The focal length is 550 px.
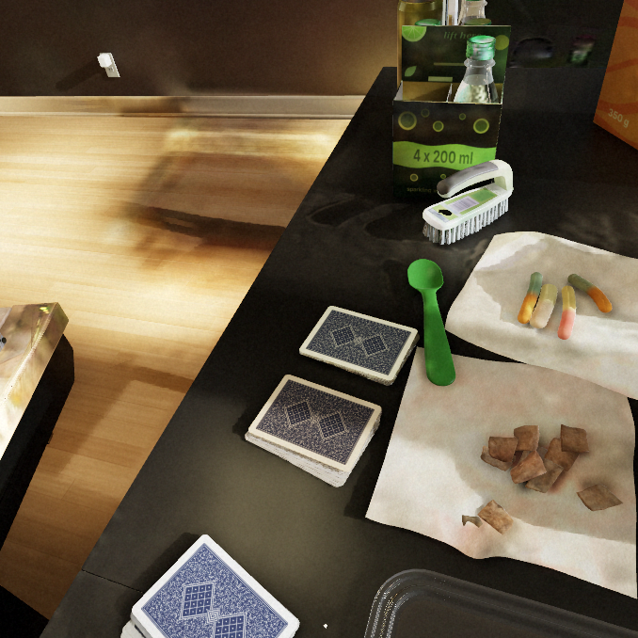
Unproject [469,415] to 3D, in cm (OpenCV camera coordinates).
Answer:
(11.5, 7.4, 42.3)

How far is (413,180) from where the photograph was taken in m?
0.628

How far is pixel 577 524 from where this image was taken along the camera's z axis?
1.171 feet

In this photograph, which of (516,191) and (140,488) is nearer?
(140,488)

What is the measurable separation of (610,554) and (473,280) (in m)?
0.262

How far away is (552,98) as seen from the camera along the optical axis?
0.789 meters

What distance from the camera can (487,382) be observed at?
1.454 ft

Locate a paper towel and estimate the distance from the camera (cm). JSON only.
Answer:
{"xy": [412, 483], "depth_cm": 38.6}

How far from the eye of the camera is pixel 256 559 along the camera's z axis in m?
0.363

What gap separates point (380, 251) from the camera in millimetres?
582

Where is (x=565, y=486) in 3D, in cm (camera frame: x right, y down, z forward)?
(16.7, 11.4, 37.6)

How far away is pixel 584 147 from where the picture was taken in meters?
0.687

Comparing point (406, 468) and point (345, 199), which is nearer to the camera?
point (406, 468)

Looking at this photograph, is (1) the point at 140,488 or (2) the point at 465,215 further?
(2) the point at 465,215

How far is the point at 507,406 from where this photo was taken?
426 millimetres

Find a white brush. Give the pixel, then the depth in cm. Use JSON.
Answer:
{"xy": [457, 217], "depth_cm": 56.1}

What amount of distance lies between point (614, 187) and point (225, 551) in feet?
1.825

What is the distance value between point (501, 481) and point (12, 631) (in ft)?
1.593

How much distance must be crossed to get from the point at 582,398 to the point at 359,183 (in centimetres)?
37.8
